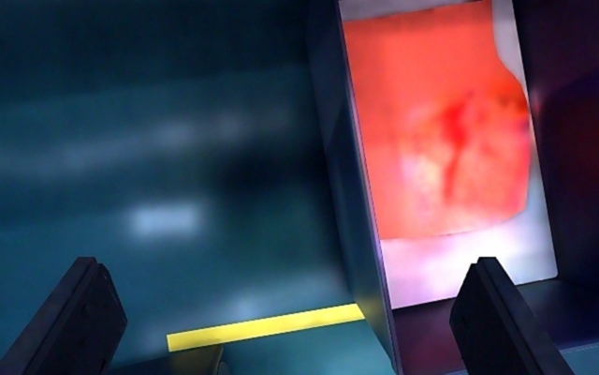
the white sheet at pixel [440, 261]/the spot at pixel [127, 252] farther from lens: The spot at pixel [127, 252]
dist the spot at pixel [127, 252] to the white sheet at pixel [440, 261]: 686 mm
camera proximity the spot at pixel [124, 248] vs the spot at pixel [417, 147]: The spot at pixel [417, 147]
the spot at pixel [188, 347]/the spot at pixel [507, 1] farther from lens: The spot at pixel [188, 347]
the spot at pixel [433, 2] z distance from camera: 706 mm
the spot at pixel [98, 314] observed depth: 87 mm
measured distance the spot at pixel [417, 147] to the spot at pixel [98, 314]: 675 mm
